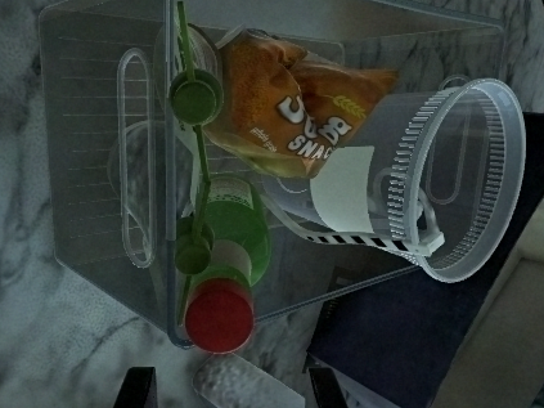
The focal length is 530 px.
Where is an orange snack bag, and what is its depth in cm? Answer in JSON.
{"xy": [283, 98], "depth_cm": 28.8}
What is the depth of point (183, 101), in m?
0.177
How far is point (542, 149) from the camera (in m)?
0.463
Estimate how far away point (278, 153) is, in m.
0.303
